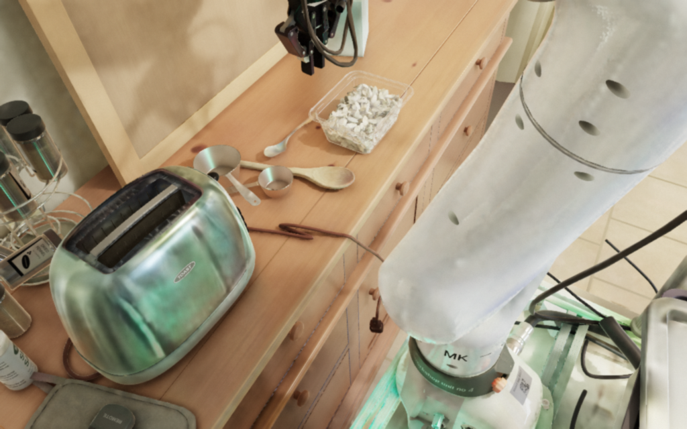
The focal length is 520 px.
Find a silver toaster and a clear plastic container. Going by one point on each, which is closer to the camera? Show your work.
Silver toaster: at (145, 269), depth ≈ 59.6 cm
Clear plastic container: at (316, 113), depth ≈ 96.2 cm
Comparison: 59.6 < 96.2
Answer: silver toaster
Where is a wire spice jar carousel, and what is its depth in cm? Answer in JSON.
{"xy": [15, 226], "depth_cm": 83.4}
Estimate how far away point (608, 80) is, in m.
0.294
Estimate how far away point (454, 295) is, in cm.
43.1
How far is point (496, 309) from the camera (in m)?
0.457
